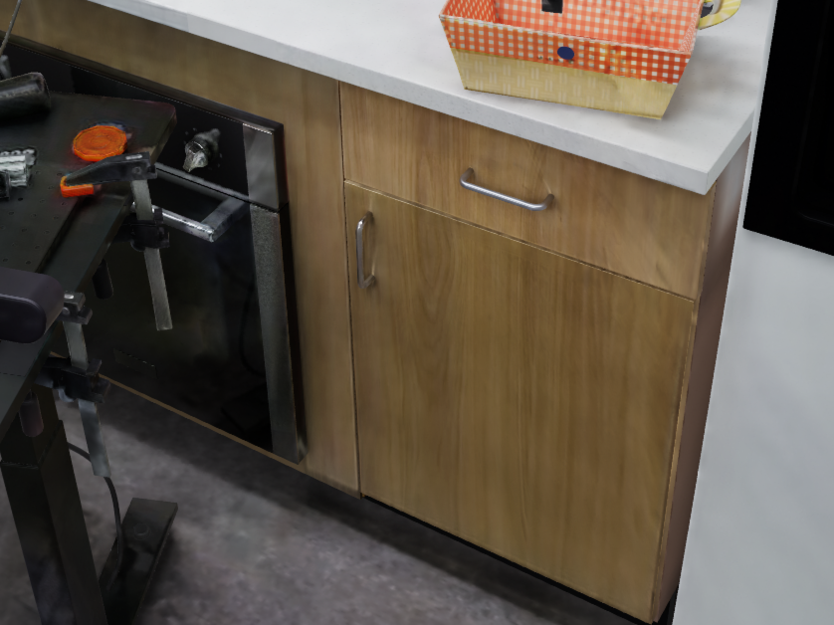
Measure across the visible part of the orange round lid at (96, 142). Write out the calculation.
True size ≈ 6.3 cm
Endpoints: (73, 150), (125, 134)
Apparent size = √((125 - 73)² + (150 - 134)²) = 54 px
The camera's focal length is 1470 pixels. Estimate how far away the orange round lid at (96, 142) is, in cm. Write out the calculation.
Depth = focal length · true size / apparent size = 1470 · 6.3 / 54 = 171.5 cm
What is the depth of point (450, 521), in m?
2.060
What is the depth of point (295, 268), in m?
1.957
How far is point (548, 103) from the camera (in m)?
1.588
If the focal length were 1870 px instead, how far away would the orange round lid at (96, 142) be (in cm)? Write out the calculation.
Depth = focal length · true size / apparent size = 1870 · 6.3 / 54 = 218.2 cm
